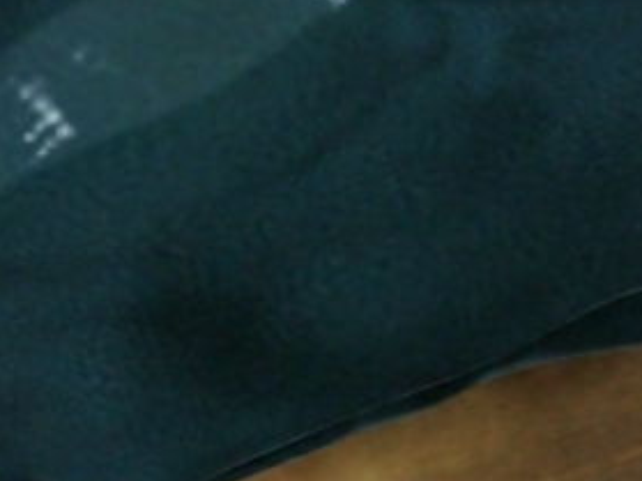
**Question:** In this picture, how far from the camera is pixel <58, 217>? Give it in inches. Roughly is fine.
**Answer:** I'd say 7 inches.

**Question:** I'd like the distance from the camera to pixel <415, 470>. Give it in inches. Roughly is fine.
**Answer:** Somewhere near 10 inches.

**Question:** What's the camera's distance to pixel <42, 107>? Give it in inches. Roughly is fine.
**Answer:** It's about 7 inches away.

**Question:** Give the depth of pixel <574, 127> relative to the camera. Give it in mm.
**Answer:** Somewhere near 178 millimetres.

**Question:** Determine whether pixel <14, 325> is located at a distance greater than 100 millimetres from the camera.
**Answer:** Yep

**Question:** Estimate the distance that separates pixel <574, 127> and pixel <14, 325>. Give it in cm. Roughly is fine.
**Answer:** It's about 7 centimetres.

